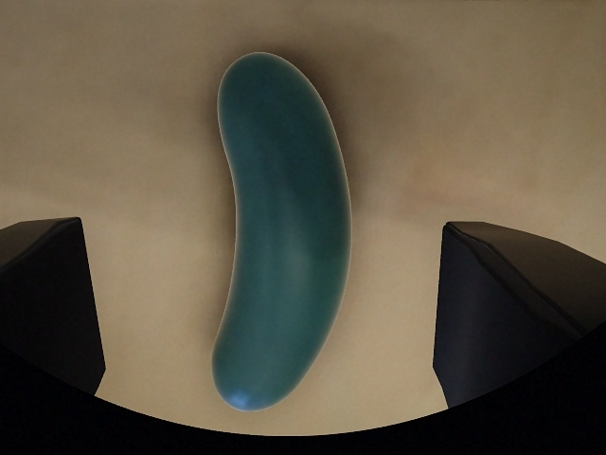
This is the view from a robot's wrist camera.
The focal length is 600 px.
Which one is more distant from the lens: the teal cucumber at (271, 293) or pixel (561, 251)?
The teal cucumber at (271, 293)
How much distance lies between the teal cucumber at (271, 293) and pixel (213, 67), point to point? Use m.
Around 0.047m
In this image, is pixel (391, 42) over 0.078m away from the camera? True or false?
True
Is pixel (553, 2) at less than 0.16m from the camera? True or false?
True
